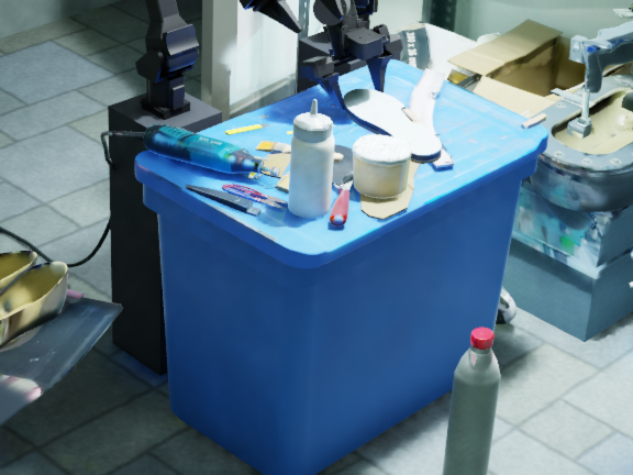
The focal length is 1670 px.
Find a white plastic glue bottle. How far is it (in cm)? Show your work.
Position in the image: (303, 187)
Edges: (290, 173), (332, 175)
Apparent span = √((332 - 290)² + (175 - 173)²) = 42 px
Actual span ≈ 6.7 cm
Depth = focal length × actual span / apparent span = 1670 × 6.7 / 42 = 266.4 cm
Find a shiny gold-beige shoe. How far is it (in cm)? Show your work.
Position in the image: (45, 280)
Edges: (16, 276), (43, 324)
Apparent span = √((43 - 16)² + (324 - 276)²) = 55 px
Actual span ≈ 8.8 cm
Depth = focal length × actual span / apparent span = 1670 × 8.8 / 55 = 267.2 cm
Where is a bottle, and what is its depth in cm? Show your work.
Position in the image: (470, 439)
Edges: (450, 399), (496, 405)
Apparent span = √((496 - 450)² + (405 - 399)²) = 46 px
Actual span ≈ 7.6 cm
Depth = focal length × actual span / apparent span = 1670 × 7.6 / 46 = 275.9 cm
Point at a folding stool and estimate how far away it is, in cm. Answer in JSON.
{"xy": [39, 363], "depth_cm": 251.4}
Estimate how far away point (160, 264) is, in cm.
283.1
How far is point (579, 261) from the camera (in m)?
3.22
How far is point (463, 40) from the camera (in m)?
3.73
